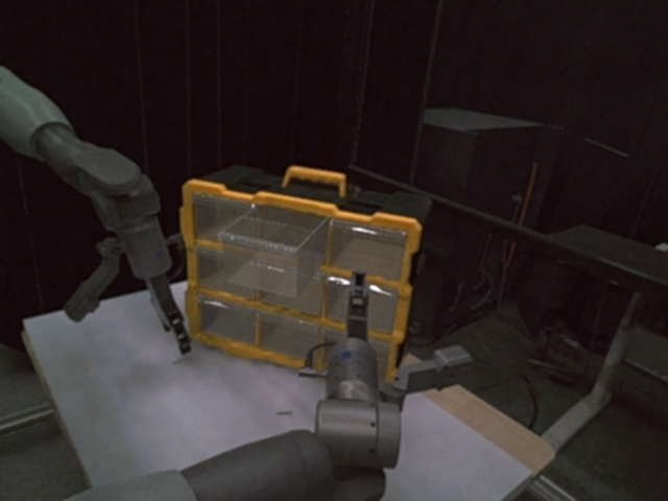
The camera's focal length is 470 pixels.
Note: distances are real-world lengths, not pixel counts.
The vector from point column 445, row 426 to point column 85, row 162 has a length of 659 mm.
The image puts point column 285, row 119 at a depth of 2207 mm.
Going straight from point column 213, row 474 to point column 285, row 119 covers 2033 mm.
